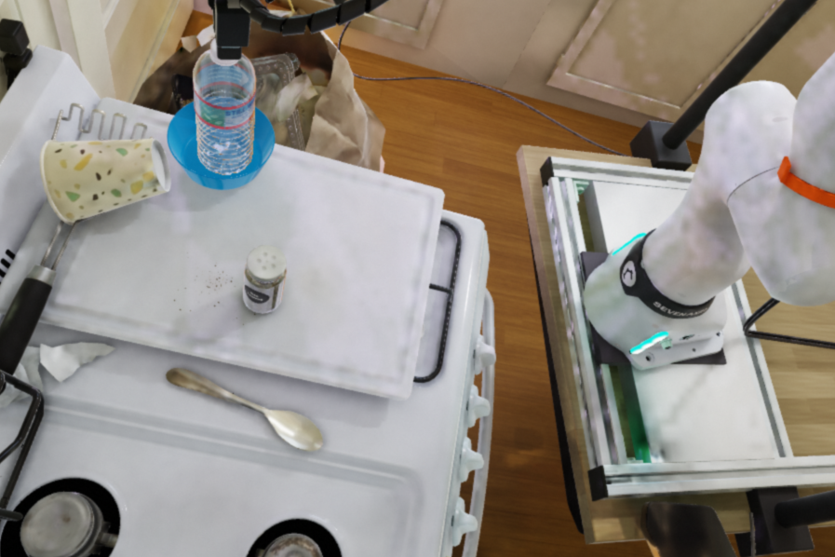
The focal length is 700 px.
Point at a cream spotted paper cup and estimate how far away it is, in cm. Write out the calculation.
Position in the image: (106, 169)
Endpoints: (104, 140), (105, 212)
Size in pixels = √((105 - 104)² + (212 - 140)²) = 72 px
Actual size ≈ 7.6 cm
Depth = focal length × actual size / size in pixels = 700 × 7.6 / 72 = 73.9 cm
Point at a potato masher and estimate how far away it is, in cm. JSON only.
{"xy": [30, 312], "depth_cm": 69.4}
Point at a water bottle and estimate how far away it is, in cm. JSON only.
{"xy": [226, 124], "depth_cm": 75.9}
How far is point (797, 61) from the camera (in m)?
2.16
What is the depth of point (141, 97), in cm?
108.6
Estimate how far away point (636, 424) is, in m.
0.96
